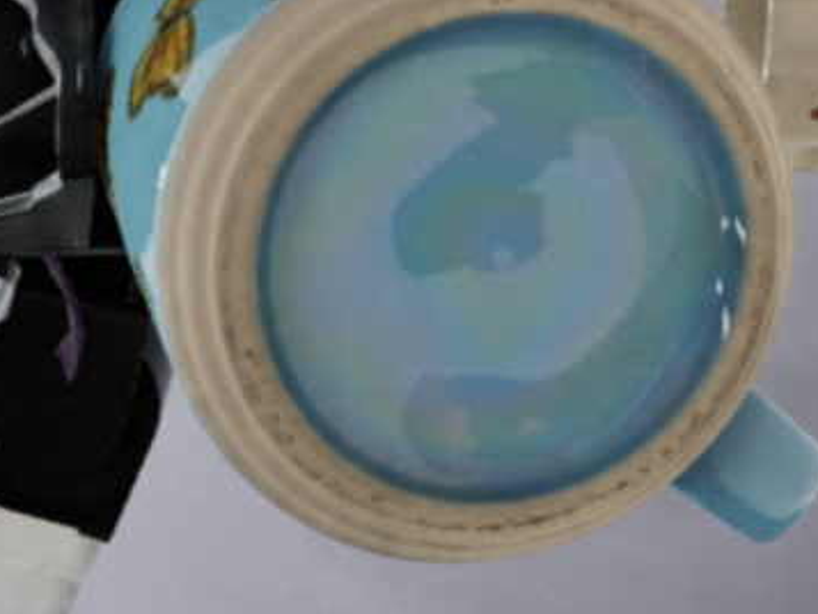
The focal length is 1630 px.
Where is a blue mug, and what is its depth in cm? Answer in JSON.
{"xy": [376, 104], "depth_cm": 19.8}
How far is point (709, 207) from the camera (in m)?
0.215
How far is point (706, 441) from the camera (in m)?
0.223
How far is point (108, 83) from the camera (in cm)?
26.8
